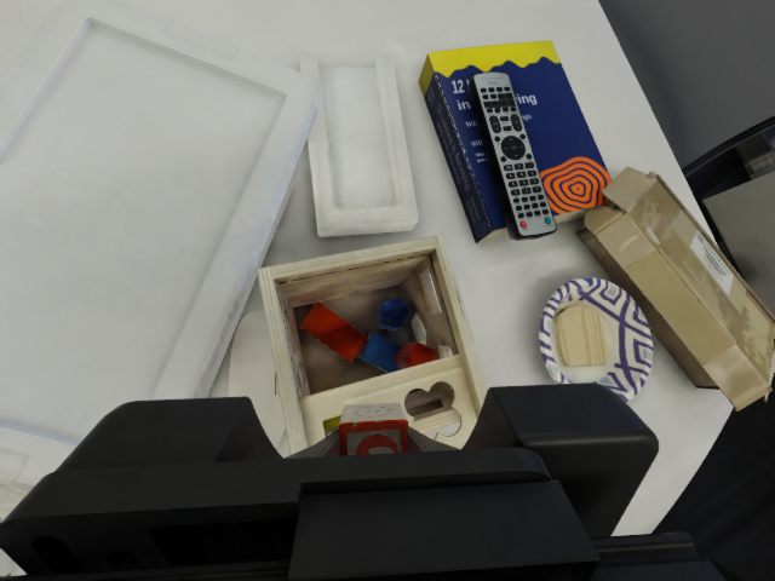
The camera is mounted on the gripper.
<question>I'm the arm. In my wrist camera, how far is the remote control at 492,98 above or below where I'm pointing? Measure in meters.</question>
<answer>Up: 0.155 metres</answer>
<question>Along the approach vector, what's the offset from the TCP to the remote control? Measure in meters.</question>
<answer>Around 0.321 metres</answer>
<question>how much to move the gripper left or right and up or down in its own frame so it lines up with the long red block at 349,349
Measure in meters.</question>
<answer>Left: 0.021 metres and down: 0.067 metres</answer>
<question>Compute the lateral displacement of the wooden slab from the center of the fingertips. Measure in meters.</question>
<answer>Right: 0.251 metres</answer>
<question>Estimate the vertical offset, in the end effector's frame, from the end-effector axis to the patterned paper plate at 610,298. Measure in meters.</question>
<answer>Down: 0.062 metres</answer>
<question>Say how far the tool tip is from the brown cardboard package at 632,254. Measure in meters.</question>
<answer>Around 0.380 metres</answer>
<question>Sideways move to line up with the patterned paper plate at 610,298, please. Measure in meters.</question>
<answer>Right: 0.296 metres</answer>
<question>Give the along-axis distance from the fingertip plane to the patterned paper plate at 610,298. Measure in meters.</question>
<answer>Around 0.232 metres</answer>
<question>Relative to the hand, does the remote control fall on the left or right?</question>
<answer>Right</answer>
